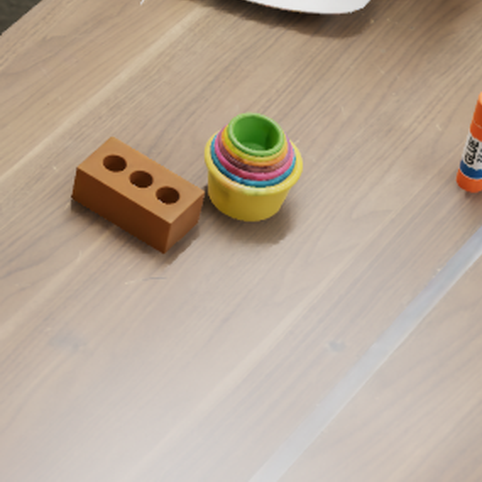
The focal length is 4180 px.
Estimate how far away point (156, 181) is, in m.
3.626
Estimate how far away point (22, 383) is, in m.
3.479
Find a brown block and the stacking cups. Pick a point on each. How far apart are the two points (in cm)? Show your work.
Brown block: at (114, 193), depth ≈ 361.1 cm
Stacking cups: at (241, 202), depth ≈ 364.6 cm
Gap in the image plane ≈ 10.7 cm
Depth gap = 364.6 - 361.1 = 3.5 cm
Distance = √(gap in the image plane² + depth gap²) = √(10.7² + 3.5²) = 11.3 cm
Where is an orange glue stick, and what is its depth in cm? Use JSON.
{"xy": [476, 159], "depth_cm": 372.7}
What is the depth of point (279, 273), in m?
3.633
